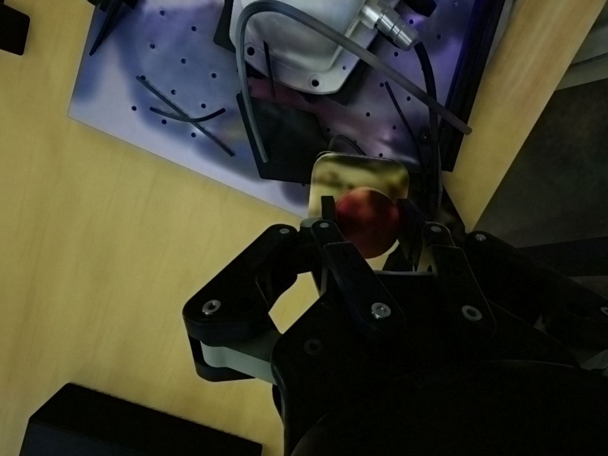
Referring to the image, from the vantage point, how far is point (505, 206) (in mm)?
1279

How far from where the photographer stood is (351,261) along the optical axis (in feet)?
0.303

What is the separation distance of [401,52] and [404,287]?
344 millimetres

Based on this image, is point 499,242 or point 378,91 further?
point 378,91

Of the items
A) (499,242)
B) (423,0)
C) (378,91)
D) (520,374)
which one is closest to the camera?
(520,374)

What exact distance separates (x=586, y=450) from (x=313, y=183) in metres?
0.166

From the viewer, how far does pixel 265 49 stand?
27.3 centimetres

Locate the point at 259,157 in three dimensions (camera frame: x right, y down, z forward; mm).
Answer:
(-54, -92, 342)

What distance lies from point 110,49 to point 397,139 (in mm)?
382

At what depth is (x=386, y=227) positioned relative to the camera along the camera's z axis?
5.72 inches

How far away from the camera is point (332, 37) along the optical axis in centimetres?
19.7

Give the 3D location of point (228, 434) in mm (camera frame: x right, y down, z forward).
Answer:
(-130, 363, 510)

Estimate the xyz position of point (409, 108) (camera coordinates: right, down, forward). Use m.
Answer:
(0.142, -0.159, 0.335)

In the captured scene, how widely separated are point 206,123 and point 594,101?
1.748 m

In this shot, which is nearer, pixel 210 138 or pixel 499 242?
pixel 499 242

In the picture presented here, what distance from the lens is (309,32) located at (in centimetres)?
23.6

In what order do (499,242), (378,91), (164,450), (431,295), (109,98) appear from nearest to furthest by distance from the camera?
1. (431,295)
2. (499,242)
3. (378,91)
4. (109,98)
5. (164,450)

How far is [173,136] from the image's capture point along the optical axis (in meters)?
0.362

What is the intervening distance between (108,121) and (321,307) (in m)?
0.413

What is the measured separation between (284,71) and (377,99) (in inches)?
4.92

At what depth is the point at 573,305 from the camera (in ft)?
0.266

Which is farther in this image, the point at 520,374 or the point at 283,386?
the point at 283,386

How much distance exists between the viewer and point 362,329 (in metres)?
0.073
